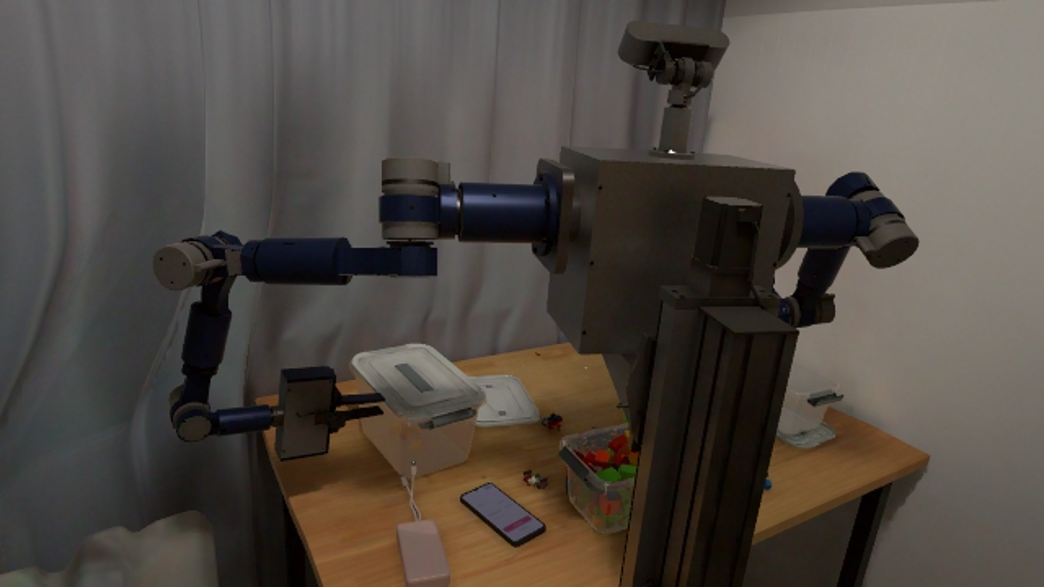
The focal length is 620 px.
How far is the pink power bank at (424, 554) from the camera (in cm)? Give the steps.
Real size ≈ 7.3 cm
Edge pixels: (399, 559), (445, 551)
Size in pixels = √((445 − 399)² + (559 − 551)²) = 47 px
Distance from the camera = focal length × real size / size in pixels = 620 × 7.3 / 47 = 96.3 cm
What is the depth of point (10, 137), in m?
0.975
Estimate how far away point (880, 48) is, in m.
1.477
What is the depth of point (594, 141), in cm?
180.3
